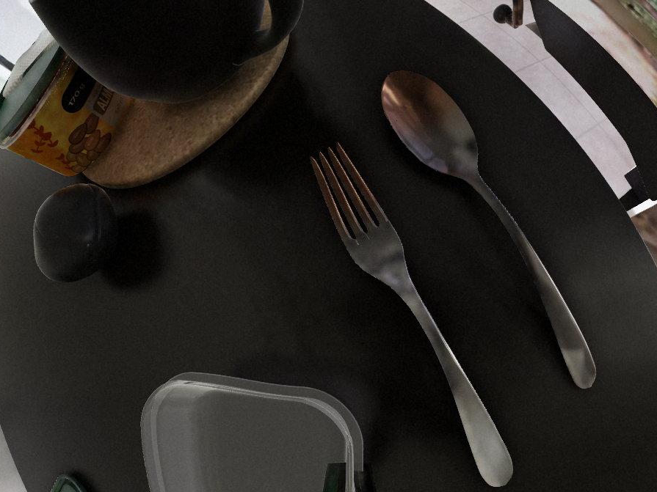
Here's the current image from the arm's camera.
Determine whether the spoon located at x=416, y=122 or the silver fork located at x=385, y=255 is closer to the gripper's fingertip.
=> silver fork
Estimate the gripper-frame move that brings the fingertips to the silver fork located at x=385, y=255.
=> 0.6 inches right, 3.5 inches up and 0.7 inches forward
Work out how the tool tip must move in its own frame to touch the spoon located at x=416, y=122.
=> 1.2 inches right, 6.0 inches up and 0.6 inches forward
